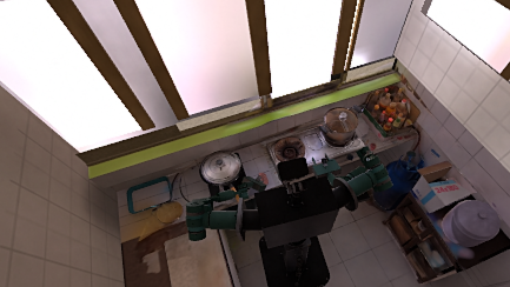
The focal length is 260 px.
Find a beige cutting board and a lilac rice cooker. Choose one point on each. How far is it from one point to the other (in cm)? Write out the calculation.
Beige cutting board: pixel (198, 281), depth ≈ 163.0 cm
Lilac rice cooker: pixel (477, 217), depth ≈ 158.6 cm
Difference in the image plane ≈ 175.0 cm
Depth difference = 163.0 - 158.6 = 4.4 cm
Straight-line distance = sqrt(difference in the image plane^2 + depth difference^2) = sqrt(175.0^2 + 4.4^2) = 175.1 cm
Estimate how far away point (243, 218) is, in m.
1.094
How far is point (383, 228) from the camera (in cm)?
252.0
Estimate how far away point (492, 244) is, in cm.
173.7
